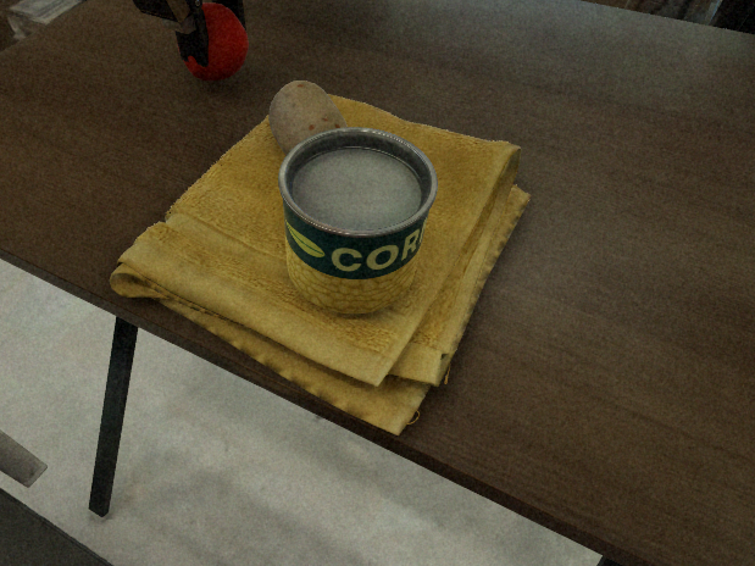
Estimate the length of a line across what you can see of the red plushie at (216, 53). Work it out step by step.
True span ≈ 5.0 cm
Endpoints: (207, 80), (231, 9)
Apparent span = √((231 − 207)² + (80 − 9)²) = 75 px
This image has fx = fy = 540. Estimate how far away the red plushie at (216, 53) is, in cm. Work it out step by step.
Depth = focal length × true span ÷ apparent span = 540 × 5.0 ÷ 75 = 36.0 cm
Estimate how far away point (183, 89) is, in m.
0.405
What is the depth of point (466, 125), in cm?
37.2
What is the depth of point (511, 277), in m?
0.289
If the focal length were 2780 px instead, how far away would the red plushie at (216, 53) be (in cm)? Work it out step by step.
Depth = focal length × true span ÷ apparent span = 2780 × 5.0 ÷ 75 = 185.3 cm
